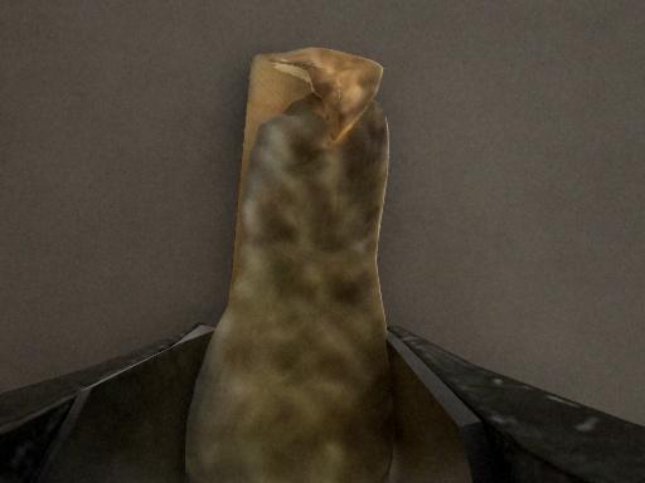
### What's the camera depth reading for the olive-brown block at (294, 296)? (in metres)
about 0.086 m

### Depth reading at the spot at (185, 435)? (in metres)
about 0.075 m

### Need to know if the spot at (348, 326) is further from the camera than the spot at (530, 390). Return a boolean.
true

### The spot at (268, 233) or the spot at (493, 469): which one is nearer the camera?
the spot at (493, 469)

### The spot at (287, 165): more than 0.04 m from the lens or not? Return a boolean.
true

